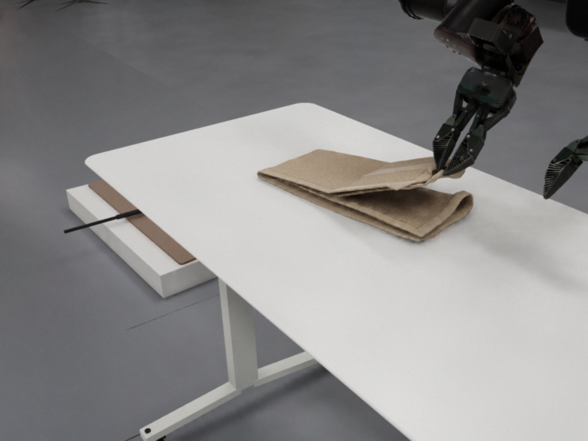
How much larger is the depth of the black rod @ (72, 229) than that of the point at (391, 176)? (Unit: m) 1.47
Say the depth of the white box @ (128, 238). (Unit: m) 2.68
Depth to the point at (287, 151), please. (Unit: m) 1.55
So how far away from us is the folded brown towel @ (412, 207) in this picture? (Unit: m) 1.25
Looking at this photo, would you say the point at (231, 155) is nearer to the camera than the point at (87, 272)? Reply YES or NO. YES.
